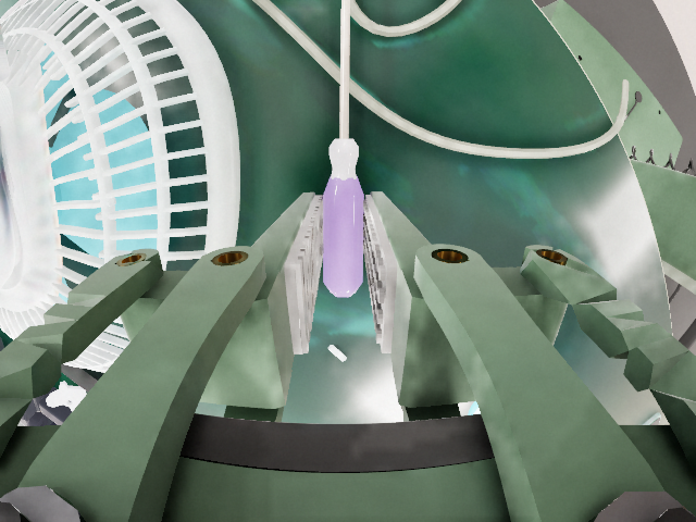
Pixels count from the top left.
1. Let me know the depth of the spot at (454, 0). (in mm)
It's roughly 97 millimeters from the lens.
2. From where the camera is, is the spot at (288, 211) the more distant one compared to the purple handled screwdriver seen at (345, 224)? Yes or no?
No.
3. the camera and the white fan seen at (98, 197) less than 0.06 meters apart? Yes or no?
No.
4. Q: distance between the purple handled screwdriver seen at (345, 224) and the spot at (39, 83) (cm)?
I get 12.9 centimeters.
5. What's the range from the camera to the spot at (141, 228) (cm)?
Looks like 12.3 centimeters.
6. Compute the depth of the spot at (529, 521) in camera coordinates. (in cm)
Looks like 1.3 centimeters.
